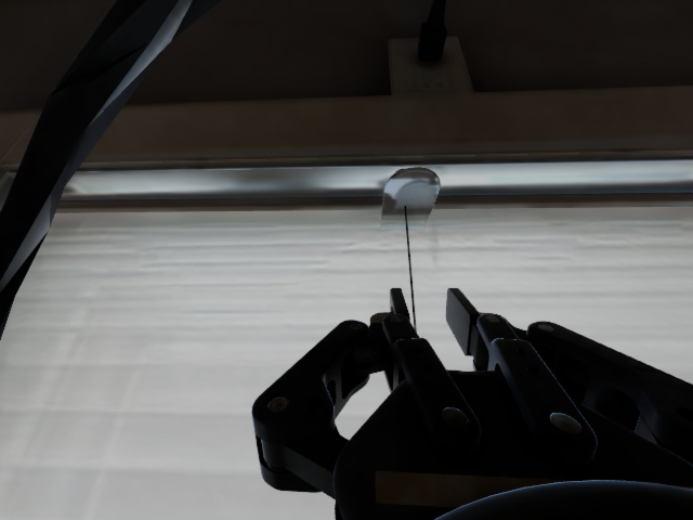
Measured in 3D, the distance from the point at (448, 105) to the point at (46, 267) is 14.9 inches.
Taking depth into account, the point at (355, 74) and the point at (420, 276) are 9.2 inches apart.
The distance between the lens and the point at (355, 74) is 11.7 inches.
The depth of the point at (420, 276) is 8.6 inches.
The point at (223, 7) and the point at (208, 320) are 17.5 inches apart.
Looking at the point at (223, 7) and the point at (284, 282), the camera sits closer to the point at (284, 282).
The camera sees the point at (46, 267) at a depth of 9.4 inches.
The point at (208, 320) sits 8.2 inches from the camera.
